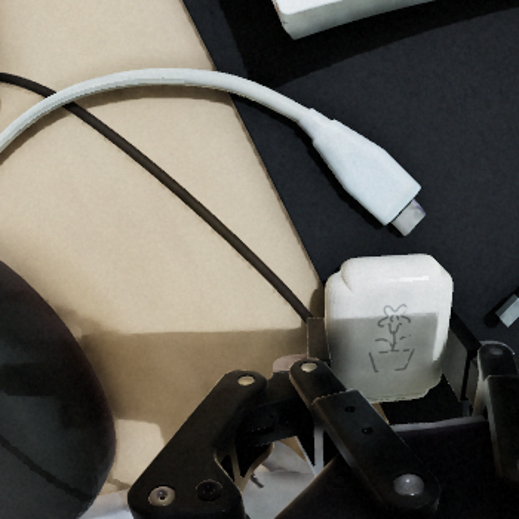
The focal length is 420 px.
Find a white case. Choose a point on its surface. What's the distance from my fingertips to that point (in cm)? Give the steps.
Where the fingertips would meet: at (379, 332), depth: about 17.0 cm
White case: at (407, 331), depth: about 14.3 cm
Forward = object depth - fingertip depth = 14.3 - 17.0 = -2.7 cm
Right of the fingertips: about 0.5 cm
Down from the fingertips: about -0.4 cm
Distance = sqrt(forward^2 + right^2 + down^2) = sqrt((-2.7)^2 + 0.5^2 + (-0.4)^2) = 2.8 cm
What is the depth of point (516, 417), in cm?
8.3
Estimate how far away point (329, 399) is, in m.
0.097
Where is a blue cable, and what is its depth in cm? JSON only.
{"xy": [510, 309], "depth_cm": 15.4}
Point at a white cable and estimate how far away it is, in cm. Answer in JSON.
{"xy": [362, 156], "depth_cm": 13.8}
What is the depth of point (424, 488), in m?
0.068
